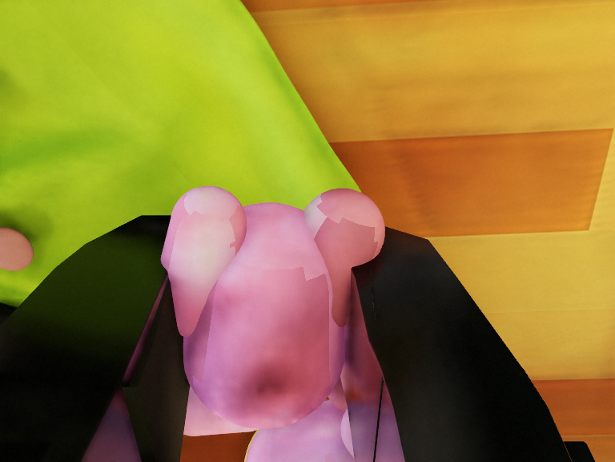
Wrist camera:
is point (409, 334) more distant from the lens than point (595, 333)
No
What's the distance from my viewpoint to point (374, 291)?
0.068 m
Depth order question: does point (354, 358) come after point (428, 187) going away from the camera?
No
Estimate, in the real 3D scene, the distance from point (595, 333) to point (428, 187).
0.077 m
